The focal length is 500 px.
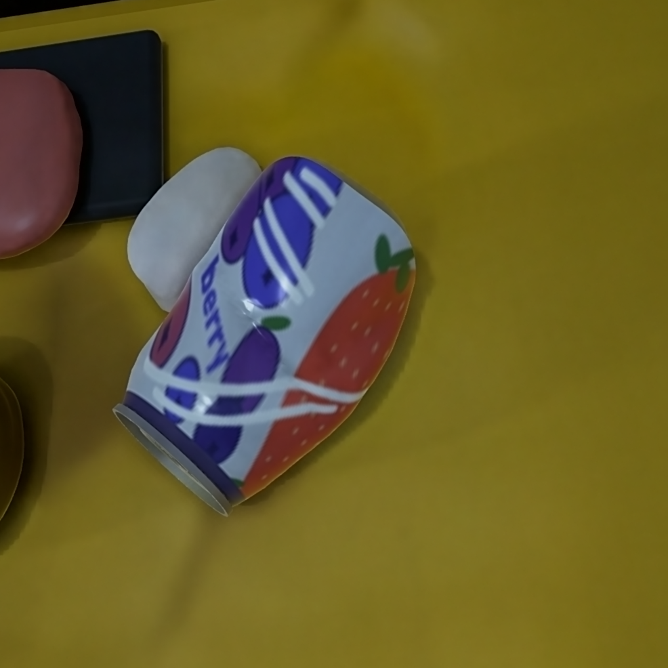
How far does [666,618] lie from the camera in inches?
7.09

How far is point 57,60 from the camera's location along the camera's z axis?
24.6 cm

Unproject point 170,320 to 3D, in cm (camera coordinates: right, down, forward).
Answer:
(-5.6, -0.5, 16.8)

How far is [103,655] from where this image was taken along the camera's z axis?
0.597 ft

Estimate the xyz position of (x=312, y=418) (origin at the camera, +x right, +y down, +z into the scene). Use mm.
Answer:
(-7, 27, 159)

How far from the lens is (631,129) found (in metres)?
0.235

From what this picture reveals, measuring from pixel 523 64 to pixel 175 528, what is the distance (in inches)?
10.43

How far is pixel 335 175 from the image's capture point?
0.155 metres

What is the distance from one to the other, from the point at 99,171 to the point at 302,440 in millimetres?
162

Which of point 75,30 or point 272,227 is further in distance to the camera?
point 75,30

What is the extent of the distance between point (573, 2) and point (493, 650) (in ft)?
0.971

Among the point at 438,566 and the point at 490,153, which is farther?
the point at 490,153

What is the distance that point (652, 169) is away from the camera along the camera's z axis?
0.229 m

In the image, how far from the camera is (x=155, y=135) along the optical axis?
0.233 meters

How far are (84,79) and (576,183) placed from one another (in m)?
0.240

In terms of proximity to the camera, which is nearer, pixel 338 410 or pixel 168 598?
pixel 338 410

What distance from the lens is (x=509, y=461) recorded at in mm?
196
